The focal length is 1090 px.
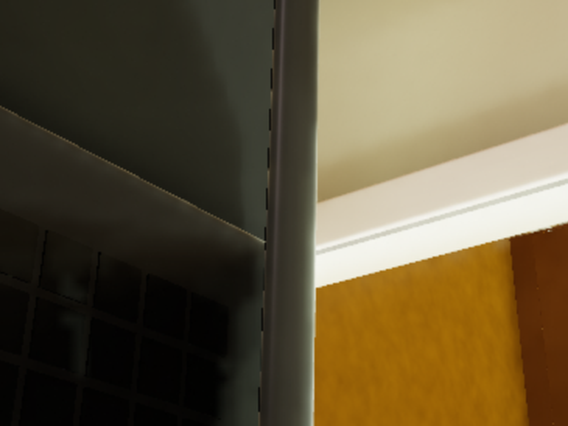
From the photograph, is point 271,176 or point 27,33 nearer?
point 271,176

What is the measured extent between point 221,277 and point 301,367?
0.749 ft

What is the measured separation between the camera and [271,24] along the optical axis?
1.388ft

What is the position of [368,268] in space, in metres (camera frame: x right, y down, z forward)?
(0.112, 0.074, 1.455)

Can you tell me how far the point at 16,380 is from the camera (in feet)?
0.872

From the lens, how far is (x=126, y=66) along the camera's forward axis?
0.349 metres

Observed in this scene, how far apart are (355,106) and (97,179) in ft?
3.791

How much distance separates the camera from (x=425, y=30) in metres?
1.405

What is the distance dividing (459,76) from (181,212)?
1.060 m

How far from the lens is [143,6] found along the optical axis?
0.363m

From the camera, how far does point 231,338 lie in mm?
335

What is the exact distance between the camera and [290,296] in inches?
4.49

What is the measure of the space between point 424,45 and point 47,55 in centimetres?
111.9

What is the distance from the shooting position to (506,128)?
1280mm

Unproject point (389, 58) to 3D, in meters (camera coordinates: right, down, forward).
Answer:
(0.140, -0.205, 1.430)

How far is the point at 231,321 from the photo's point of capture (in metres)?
0.337

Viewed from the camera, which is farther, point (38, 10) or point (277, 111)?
point (38, 10)

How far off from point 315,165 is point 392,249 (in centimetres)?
127.7

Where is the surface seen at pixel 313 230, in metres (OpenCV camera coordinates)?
(0.003, 0.002, 0.118)
